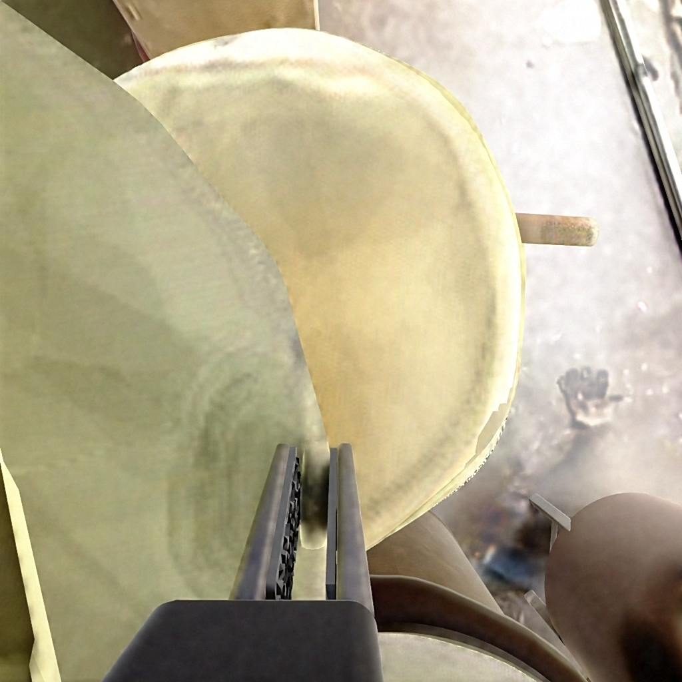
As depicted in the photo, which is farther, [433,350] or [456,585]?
[456,585]

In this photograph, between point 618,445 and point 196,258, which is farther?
point 618,445

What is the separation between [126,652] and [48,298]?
0.14m

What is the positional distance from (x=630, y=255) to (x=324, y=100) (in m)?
1.12

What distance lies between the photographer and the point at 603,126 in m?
1.19

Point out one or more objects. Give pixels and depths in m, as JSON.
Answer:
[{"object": "short brown rod", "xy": [538, 222], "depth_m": 0.344}]

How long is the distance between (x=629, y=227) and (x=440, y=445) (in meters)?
1.15

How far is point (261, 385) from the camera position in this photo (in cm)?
16.0

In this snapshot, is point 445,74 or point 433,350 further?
point 445,74

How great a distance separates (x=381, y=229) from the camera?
326 mm

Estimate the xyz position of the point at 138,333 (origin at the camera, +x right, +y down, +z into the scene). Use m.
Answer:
(-0.069, -0.003, 0.154)

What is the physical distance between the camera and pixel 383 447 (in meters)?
0.32

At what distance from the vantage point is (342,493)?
118 millimetres

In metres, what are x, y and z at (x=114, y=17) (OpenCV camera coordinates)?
(-0.620, -0.885, 1.246)

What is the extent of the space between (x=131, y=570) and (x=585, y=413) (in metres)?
1.20

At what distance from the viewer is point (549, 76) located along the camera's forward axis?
47.64 inches

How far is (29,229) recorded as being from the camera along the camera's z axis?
147 millimetres

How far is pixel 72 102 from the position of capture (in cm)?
15.0
